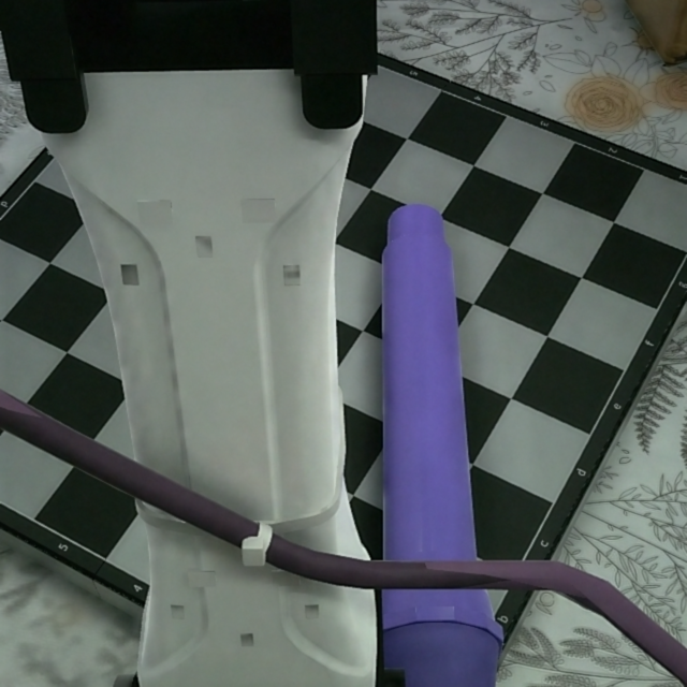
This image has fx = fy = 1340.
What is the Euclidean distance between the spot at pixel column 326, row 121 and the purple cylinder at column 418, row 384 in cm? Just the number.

29.2

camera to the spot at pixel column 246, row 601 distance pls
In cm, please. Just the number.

32.8

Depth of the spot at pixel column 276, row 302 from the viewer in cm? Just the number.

27.6

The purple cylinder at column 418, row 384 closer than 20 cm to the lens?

No

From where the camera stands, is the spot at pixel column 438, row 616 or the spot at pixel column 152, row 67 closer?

spot at pixel column 152, row 67

